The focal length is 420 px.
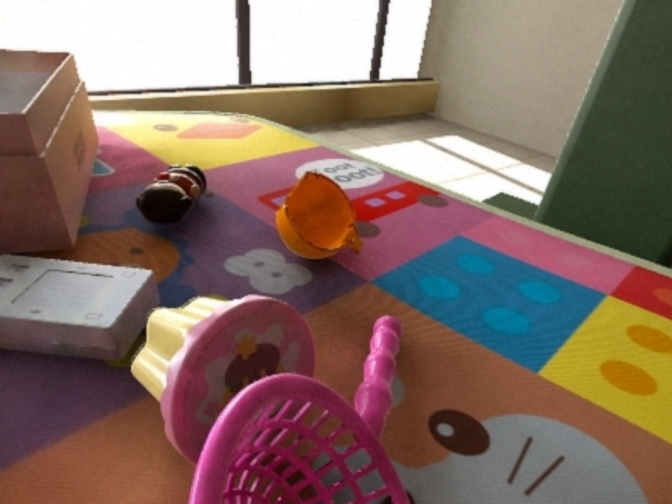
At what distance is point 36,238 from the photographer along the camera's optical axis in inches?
9.19

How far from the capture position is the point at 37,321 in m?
0.160

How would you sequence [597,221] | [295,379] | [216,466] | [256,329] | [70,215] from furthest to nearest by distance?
[597,221], [70,215], [256,329], [295,379], [216,466]

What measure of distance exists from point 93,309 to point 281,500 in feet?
0.372

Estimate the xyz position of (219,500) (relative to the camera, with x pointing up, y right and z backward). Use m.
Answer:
(-0.040, -0.019, -0.060)

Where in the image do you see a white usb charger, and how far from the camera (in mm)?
[84,296], 177 mm

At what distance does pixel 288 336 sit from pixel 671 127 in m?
0.434

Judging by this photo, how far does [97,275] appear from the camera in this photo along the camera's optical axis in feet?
0.629

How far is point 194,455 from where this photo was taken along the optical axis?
0.366 feet

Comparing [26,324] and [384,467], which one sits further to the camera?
[26,324]

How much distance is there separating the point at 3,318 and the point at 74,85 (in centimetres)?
25.3

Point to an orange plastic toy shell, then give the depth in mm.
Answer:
(315, 196), 283 mm

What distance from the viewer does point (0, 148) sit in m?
0.214

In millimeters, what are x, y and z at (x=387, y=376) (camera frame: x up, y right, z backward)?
(-47, 19, -146)

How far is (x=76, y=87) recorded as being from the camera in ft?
1.176

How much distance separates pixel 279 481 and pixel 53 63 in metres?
0.394

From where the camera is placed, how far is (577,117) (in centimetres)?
46.2

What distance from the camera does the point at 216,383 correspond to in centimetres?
11.5

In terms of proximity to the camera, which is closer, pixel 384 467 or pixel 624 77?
pixel 384 467
